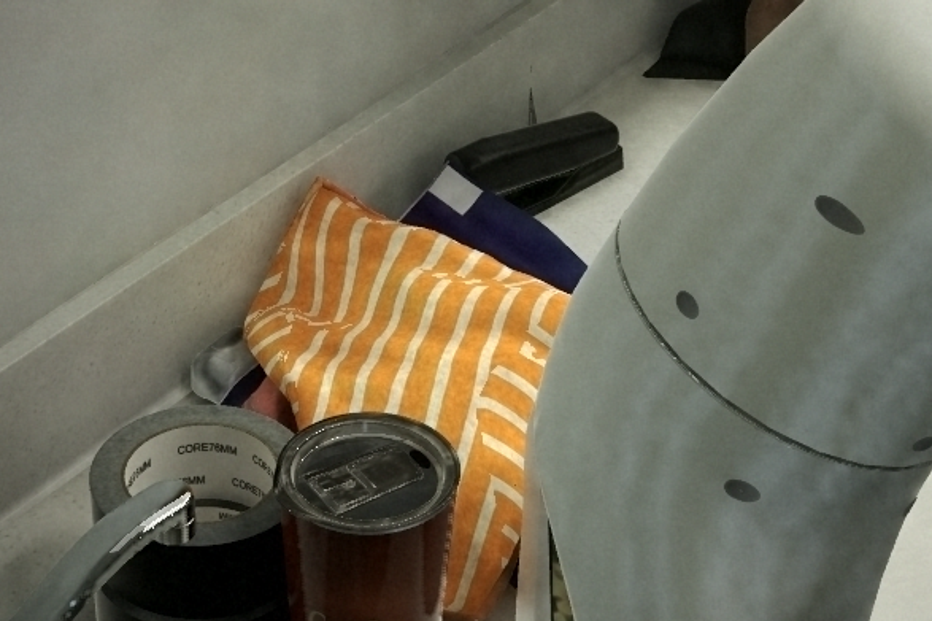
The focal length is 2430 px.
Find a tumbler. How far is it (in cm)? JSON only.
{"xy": [337, 610], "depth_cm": 118.4}
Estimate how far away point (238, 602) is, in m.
1.225
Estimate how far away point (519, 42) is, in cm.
163.6
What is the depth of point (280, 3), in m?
1.412
